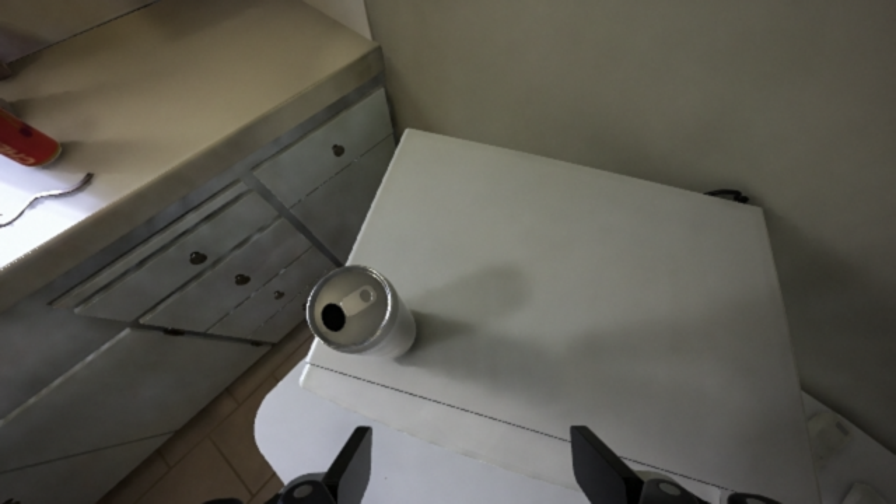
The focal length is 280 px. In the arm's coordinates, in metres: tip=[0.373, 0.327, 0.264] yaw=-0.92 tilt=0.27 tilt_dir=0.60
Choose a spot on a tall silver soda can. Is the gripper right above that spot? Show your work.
Tall silver soda can: pixel (382, 325)
Going straight down, the gripper lands at: (456, 397)
Gap right in the picture ≈ -0.051 m
Gap up in the picture ≈ 0.054 m
Picture right, in the arm's axes = (cos(yaw), sin(yaw)) = (cos(-0.92), sin(-0.92)) = (0.606, -0.796)
Picture up, in the arm's axes = (-sin(yaw), cos(yaw)) = (0.796, 0.606)
Move = gap right × picture right + gap up × picture up = -0.051 × (0.606, -0.796) + 0.054 × (0.796, 0.606) = (0.012, 0.073) m
New position = tip + move = (0.373, 0.327) + (0.012, 0.073) = (0.385, 0.400) m
Distance to move = √(0.012² + 0.073²) = 0.074 m
Lined up (within 0.02 m)? 0.074 ≥ 0.02, so no
